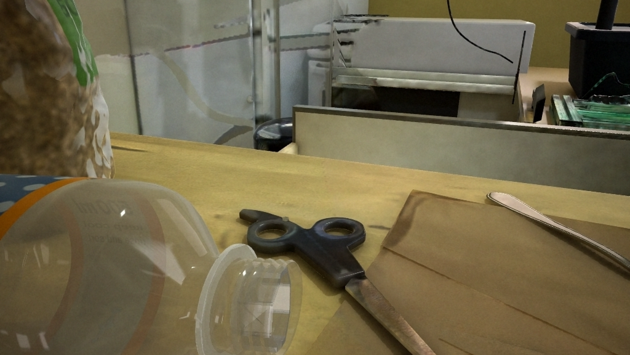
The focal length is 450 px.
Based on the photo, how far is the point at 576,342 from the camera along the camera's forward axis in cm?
16.4

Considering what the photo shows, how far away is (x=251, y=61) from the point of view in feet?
6.383

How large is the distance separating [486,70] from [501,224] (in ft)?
5.377

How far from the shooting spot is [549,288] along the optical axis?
194mm

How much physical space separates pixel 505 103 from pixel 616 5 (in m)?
0.716

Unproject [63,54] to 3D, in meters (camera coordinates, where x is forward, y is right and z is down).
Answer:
(0.213, -0.118, -0.058)

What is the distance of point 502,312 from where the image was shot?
180 millimetres

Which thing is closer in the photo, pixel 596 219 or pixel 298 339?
pixel 298 339

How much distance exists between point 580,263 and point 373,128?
20.23 inches

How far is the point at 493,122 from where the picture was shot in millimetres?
655

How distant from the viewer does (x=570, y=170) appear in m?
0.635

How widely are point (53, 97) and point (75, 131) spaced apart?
0.069 ft

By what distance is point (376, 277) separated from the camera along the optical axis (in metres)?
0.201

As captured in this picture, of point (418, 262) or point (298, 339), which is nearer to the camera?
point (298, 339)

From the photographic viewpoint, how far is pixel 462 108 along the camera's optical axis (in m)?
1.781

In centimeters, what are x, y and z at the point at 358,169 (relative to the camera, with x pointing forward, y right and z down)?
(33.7, 3.3, -0.6)

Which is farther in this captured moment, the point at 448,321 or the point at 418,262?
the point at 418,262
